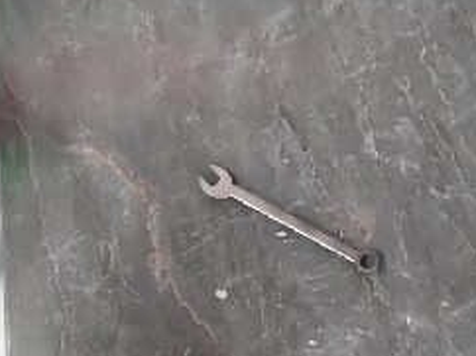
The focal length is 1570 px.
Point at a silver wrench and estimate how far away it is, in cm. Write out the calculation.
Pixel: (225, 181)
Edges: (217, 182), (377, 271)
Apparent size = √((377 - 217)² + (271 - 182)²) = 183 px
Physical size ≈ 13.0 cm
Depth = focal length · physical size / apparent size = 1570 · 13.0 / 183 = 111.5 cm
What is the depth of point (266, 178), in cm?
113.3
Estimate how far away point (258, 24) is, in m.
1.179
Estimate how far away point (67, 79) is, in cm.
116.9
